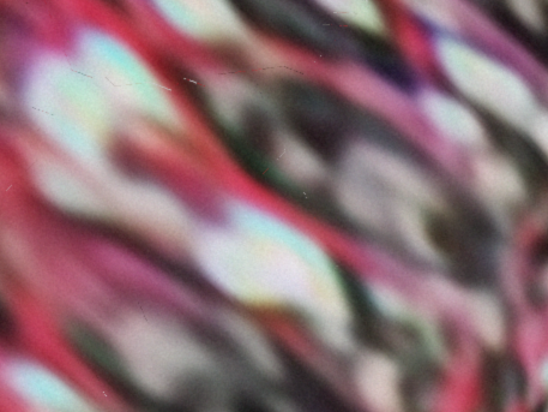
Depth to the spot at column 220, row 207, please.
Its depth is about 52.2 cm.
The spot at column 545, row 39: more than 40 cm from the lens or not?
yes
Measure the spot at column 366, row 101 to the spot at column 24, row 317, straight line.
About 10.6 cm, straight-line.
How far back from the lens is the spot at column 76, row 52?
54.7 cm, roughly.
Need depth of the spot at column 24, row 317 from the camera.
Looks like 50.6 cm.
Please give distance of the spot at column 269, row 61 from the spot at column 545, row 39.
I get 7.4 cm.
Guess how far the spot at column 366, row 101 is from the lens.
Estimated at 53.8 cm.
